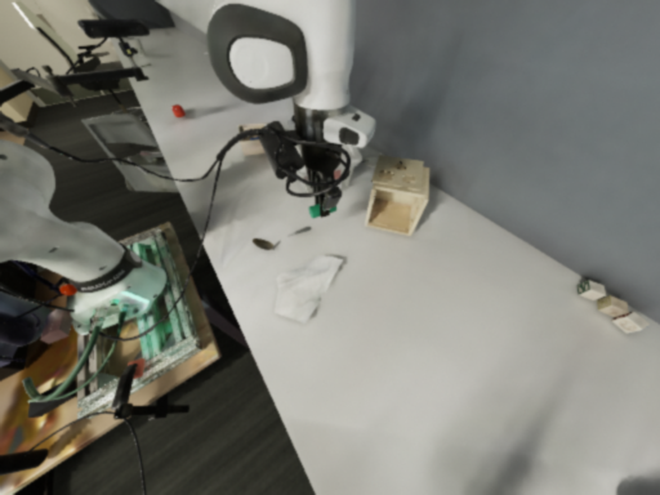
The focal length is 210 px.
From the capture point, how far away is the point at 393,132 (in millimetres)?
787

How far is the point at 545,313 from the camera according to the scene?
0.479 metres

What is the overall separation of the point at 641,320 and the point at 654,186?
0.917 ft

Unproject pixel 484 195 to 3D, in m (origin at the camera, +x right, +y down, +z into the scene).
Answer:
(0.471, -0.160, 0.633)

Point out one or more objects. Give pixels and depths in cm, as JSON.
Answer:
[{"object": "crumpled white sheet", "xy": [291, 290], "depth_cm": 50.9}, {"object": "wooden toy box", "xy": [388, 206], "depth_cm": 67.9}, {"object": "wooden block", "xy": [605, 306], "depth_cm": 47.1}]

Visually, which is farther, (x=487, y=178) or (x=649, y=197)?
(x=487, y=178)

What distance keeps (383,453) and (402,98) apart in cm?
92.5

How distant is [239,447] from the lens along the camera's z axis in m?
1.119

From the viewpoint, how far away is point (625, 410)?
1.229 ft

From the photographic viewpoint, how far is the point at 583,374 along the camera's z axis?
0.408 metres

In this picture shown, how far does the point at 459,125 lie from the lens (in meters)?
0.597

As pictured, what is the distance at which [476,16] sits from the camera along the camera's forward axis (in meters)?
0.466

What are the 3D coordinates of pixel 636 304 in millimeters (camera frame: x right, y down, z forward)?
(707, 133, 479)

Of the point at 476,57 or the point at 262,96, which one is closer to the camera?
the point at 262,96

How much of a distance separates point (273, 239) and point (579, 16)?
0.758 metres

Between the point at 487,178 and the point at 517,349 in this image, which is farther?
the point at 487,178

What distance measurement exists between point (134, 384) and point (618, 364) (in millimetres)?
1036

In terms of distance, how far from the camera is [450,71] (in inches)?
21.80
